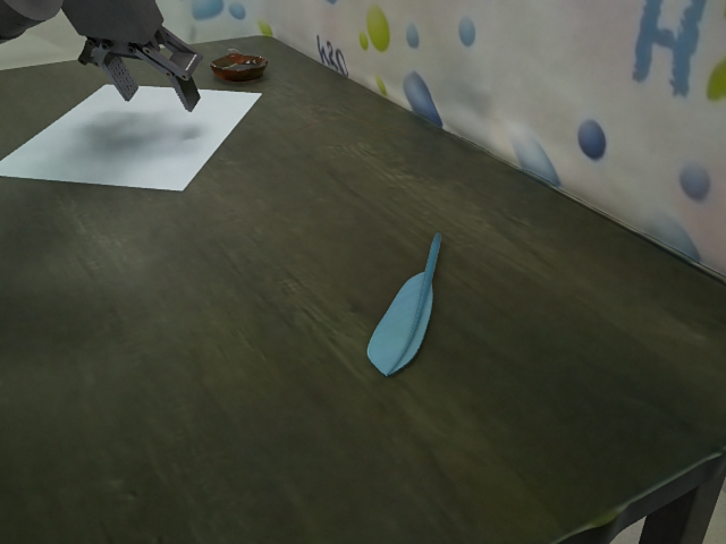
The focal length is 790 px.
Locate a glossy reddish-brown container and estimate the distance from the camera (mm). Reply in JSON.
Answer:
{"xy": [243, 65], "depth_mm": 1079}

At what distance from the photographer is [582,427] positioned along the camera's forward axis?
48.2 cm

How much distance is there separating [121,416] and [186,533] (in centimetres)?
10.6

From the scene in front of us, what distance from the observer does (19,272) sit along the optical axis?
630 mm

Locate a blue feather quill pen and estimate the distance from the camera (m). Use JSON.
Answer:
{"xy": [402, 345], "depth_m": 0.547}

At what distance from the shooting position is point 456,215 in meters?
0.725

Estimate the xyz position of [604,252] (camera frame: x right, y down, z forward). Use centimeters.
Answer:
(20.6, -1.7, 67.0)

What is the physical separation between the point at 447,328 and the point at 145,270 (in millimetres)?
249

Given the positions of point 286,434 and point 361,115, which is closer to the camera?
point 286,434

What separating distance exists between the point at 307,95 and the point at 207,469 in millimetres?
658

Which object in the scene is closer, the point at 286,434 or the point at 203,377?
the point at 286,434

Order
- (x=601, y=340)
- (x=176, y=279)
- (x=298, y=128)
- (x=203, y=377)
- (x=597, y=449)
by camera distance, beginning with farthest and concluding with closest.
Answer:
1. (x=298, y=128)
2. (x=176, y=279)
3. (x=601, y=340)
4. (x=203, y=377)
5. (x=597, y=449)

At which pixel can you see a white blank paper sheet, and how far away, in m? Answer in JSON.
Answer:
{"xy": [114, 126], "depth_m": 0.905}

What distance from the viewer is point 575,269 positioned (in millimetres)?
645

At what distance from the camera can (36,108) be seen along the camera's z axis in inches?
37.75

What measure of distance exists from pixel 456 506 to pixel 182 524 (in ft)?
0.483

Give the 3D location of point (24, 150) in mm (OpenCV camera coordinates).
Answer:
(-363, -131, 842)

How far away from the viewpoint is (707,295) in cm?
61.3

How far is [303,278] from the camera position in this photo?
2.060 feet

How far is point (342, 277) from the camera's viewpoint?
0.630 meters
